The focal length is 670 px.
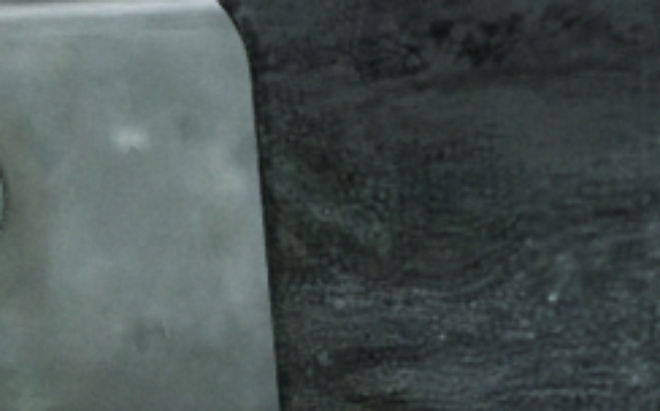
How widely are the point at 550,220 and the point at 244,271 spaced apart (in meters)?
0.225

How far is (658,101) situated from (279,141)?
0.420 feet

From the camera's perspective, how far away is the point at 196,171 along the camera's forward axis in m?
0.400

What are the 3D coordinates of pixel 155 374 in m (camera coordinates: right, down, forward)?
(-0.115, 0.110, 0.449)

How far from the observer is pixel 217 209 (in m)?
0.405

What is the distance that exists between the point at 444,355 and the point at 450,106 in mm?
95

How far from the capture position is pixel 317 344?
0.854ft

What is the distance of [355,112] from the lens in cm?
23.0

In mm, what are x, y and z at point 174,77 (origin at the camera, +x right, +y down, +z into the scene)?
(-90, -75, 382)

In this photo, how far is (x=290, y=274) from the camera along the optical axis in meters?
0.253

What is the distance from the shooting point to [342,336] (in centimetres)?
25.8

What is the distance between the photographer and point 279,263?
25.2 cm

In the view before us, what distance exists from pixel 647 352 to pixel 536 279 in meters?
0.049

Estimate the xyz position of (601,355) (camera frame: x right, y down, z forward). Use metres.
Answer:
(0.100, 0.054, 0.248)

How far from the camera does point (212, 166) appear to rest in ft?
1.301

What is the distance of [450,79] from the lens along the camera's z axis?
0.731ft

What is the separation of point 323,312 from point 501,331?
0.066 m
